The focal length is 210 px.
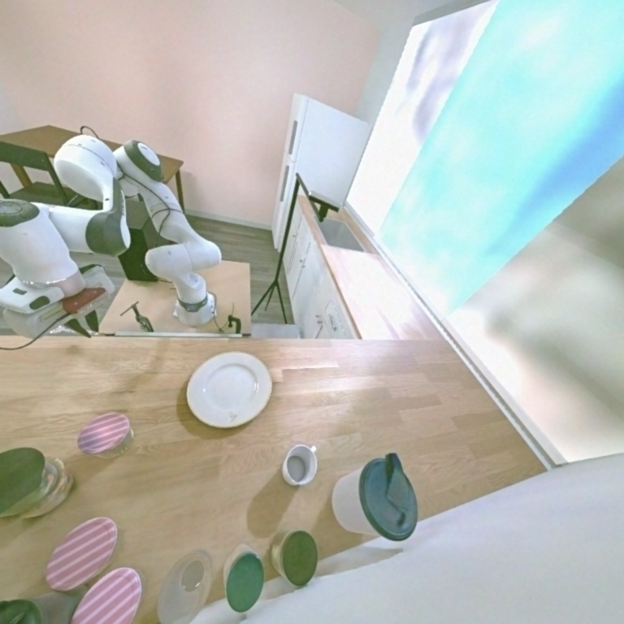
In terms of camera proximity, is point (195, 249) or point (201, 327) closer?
point (195, 249)

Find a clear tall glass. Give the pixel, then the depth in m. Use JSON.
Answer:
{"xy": [180, 588], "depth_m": 0.387}

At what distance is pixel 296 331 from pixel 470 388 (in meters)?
1.21

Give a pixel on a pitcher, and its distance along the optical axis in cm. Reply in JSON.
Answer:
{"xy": [348, 504], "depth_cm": 47.9}

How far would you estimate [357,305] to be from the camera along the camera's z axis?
4.093ft

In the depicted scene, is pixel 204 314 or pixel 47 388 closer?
pixel 47 388

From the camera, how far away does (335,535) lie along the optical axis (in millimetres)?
526

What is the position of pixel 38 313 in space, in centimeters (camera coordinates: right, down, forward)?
(-57.1, 0.3, 43.3)

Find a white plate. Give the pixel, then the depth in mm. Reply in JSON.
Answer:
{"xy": [227, 402], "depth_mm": 659}

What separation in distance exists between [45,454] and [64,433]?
4.4 cm

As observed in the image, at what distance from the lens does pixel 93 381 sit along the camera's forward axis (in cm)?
60.2

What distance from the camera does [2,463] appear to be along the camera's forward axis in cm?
35.1

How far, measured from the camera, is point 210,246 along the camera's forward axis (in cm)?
81.2

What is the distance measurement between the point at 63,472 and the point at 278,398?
48.9cm

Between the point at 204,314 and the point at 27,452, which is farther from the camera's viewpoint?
the point at 204,314

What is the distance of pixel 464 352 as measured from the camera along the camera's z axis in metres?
1.23

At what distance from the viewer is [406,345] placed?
1.12 metres

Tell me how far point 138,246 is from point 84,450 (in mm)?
835

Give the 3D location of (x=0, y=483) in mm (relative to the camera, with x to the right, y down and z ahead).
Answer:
(-505, 279, 336)

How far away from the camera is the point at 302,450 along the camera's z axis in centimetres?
58.4
